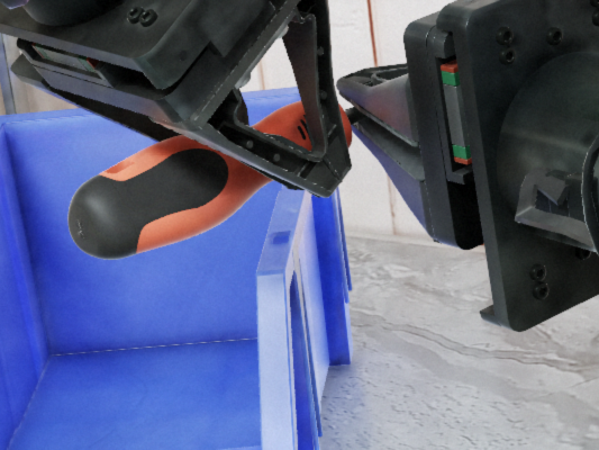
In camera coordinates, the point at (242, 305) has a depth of 108.3 cm.
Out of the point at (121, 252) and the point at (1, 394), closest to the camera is the point at (121, 252).
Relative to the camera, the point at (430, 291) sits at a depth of 112.2 cm.
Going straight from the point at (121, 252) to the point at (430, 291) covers 38.8 cm.
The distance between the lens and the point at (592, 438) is 96.8 cm.
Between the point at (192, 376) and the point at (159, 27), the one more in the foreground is the point at (159, 27).
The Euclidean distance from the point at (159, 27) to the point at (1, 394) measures 35.4 cm.
